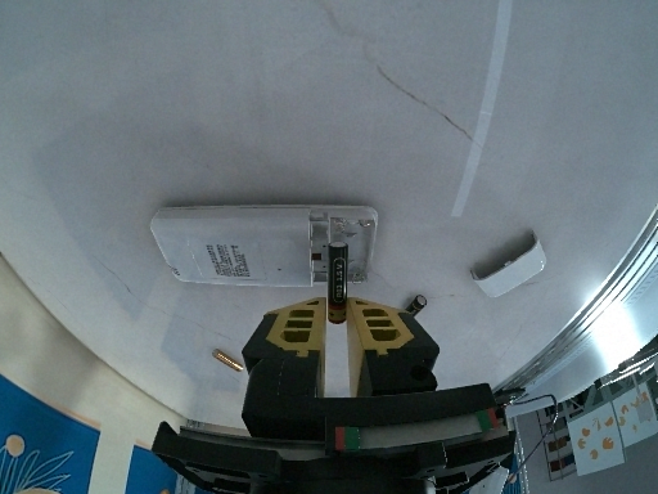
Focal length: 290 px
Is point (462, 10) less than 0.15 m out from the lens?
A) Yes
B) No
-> A
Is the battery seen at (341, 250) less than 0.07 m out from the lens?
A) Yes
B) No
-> B
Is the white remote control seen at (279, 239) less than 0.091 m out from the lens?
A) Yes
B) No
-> B
